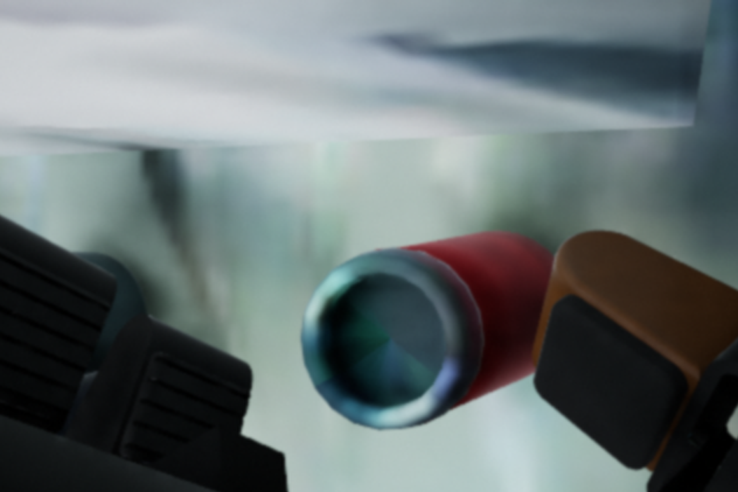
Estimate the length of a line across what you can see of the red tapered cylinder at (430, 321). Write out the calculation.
Real size ≈ 3.1 cm
Endpoints: (417, 243), (445, 412)
Size in the image = sqrt((445 - 417)^2 + (412 - 243)^2) = 171 px
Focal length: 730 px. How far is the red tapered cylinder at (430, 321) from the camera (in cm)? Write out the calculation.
Depth = focal length * real size / size in the image = 730 * 3.1 / 171 = 13.2 cm
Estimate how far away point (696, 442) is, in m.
0.101
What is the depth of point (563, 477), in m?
0.204
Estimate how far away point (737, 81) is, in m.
0.185
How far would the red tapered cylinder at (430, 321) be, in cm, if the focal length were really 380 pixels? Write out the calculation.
Depth = focal length * real size / size in the image = 380 * 3.1 / 171 = 6.9 cm
